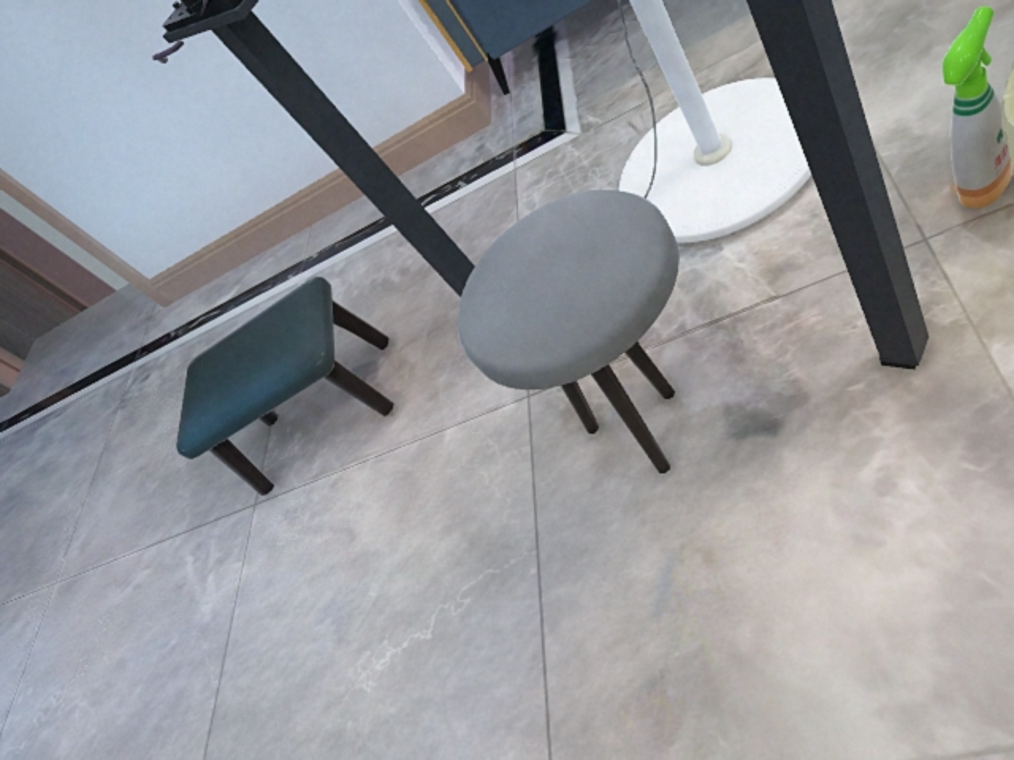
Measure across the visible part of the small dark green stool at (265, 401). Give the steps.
Real size: about 41.5 cm
Edge pixels: (183, 456), (376, 328)
Apparent size = sqrt((376 - 183)^2 + (456 - 328)^2) = 232 px
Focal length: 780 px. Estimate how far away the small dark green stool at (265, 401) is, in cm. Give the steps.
Distance = focal length * real size / apparent size = 780 * 41.5 / 232 = 139.5 cm
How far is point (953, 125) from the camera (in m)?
0.94
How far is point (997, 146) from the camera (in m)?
0.94
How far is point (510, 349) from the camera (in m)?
0.88
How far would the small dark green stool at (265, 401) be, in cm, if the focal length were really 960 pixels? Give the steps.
Distance = focal length * real size / apparent size = 960 * 41.5 / 232 = 171.7 cm
